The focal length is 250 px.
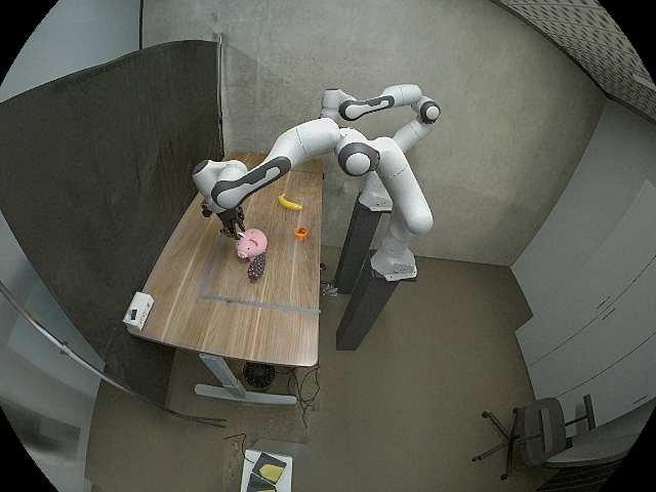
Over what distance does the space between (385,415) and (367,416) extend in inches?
5.08

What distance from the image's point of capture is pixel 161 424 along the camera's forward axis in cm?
105.3

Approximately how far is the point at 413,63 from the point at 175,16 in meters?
1.661

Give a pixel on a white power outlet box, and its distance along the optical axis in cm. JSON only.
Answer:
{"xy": [139, 306], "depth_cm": 72.5}

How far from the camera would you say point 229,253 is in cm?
104.3

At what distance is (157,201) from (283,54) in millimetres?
1180

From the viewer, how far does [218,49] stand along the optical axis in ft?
3.858

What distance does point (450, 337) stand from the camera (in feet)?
6.125

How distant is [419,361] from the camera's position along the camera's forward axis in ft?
5.551

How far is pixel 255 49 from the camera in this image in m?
1.228

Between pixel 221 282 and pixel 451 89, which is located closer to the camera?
pixel 221 282

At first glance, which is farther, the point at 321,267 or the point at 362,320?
the point at 321,267

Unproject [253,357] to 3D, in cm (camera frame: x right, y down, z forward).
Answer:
(-24.5, 36.7, 74.9)

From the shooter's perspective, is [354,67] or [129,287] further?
[354,67]

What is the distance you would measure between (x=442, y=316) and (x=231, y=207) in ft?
6.544

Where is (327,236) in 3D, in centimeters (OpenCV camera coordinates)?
(-0.5, -9.0, 233.1)

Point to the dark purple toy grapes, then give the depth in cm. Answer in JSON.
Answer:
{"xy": [254, 264], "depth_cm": 94.9}

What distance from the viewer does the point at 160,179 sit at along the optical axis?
0.915m

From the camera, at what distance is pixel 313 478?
1.029 m
